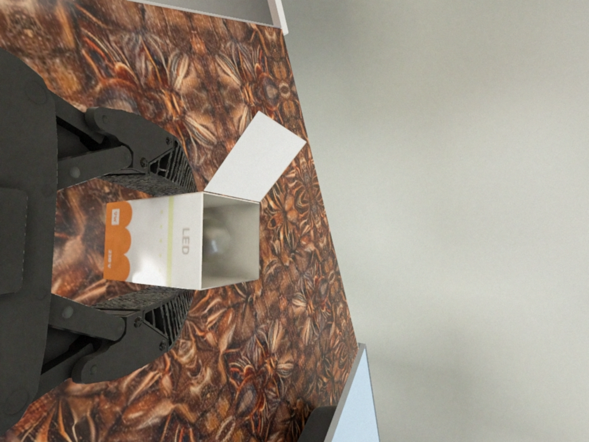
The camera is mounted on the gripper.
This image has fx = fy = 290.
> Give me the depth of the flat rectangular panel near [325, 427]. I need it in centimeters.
41.4
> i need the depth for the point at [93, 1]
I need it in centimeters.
22.0
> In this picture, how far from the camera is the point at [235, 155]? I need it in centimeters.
14.3
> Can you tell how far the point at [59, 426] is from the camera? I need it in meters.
0.194
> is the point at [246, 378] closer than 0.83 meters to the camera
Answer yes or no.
yes
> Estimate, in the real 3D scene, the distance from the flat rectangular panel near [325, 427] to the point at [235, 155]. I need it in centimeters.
43.1
